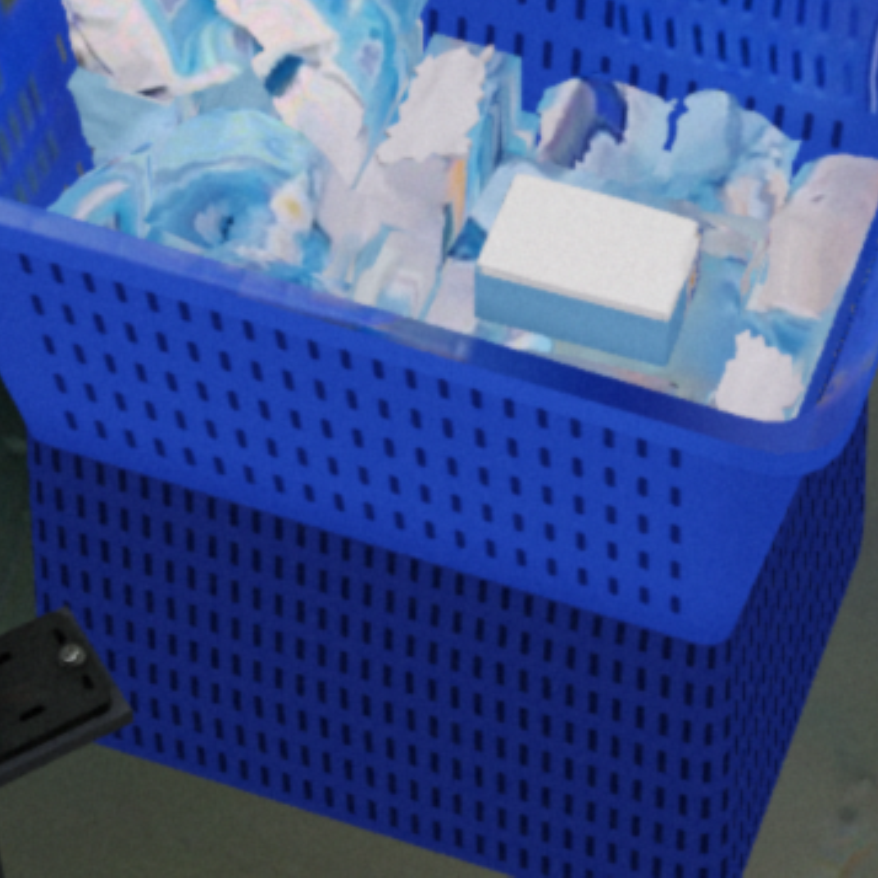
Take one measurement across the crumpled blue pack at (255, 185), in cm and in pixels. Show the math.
Real size ≈ 13.8 cm
Endpoints: (160, 162), (349, 209)
Size in pixels = √((349 - 160)² + (209 - 162)²) = 195 px
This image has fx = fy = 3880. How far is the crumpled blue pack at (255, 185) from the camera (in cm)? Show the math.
Depth = focal length × real size / size in pixels = 3880 × 13.8 / 195 = 274.6 cm
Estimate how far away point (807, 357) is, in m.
2.789
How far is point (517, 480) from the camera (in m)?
2.637
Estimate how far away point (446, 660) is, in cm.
288.5
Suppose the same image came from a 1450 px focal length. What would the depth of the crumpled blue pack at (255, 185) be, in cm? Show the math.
Depth = focal length × real size / size in pixels = 1450 × 13.8 / 195 = 102.6 cm
